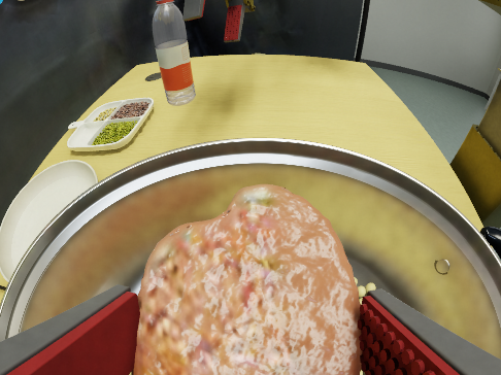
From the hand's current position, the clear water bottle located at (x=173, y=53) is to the left.
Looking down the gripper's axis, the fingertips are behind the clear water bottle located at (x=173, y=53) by 267 millimetres.
